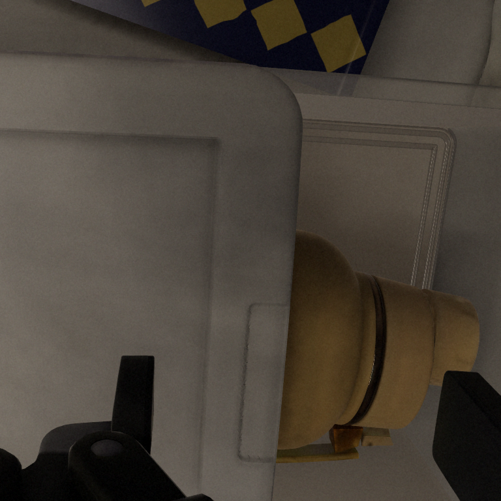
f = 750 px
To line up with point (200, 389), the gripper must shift left.
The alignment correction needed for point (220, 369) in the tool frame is 1 cm left and 3 cm down.
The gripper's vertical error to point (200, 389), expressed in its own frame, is 4 cm down.
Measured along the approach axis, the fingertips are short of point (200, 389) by 7 cm.
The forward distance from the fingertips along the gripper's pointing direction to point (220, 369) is 7 cm.
